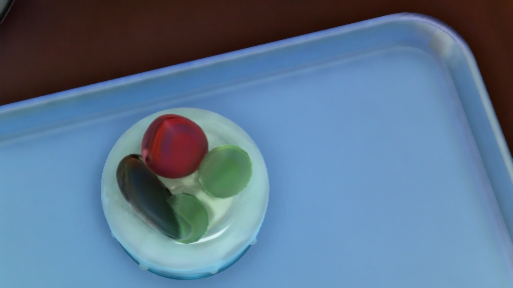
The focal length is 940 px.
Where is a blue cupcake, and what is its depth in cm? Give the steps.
Position in the image: (197, 164)
Opposite edges: (185, 108), (185, 279)
Size in pixels = 279 - 108 = 171 px
Physical size ~ 7.1 cm
Distance = focal length * physical size / size in pixels = 940 * 7.1 / 171 = 39.0 cm
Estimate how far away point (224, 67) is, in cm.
41.5
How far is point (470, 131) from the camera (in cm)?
42.1
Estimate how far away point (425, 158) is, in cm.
41.8
